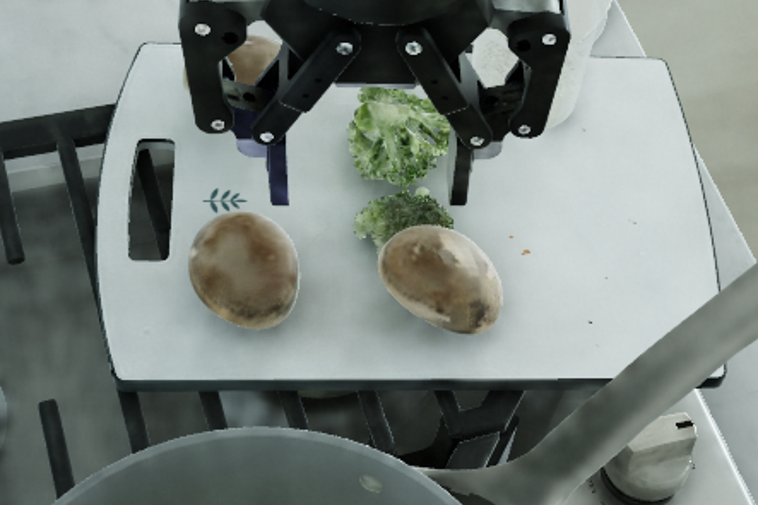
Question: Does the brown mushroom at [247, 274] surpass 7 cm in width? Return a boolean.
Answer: false

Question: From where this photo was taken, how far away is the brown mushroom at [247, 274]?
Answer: about 71.1 cm

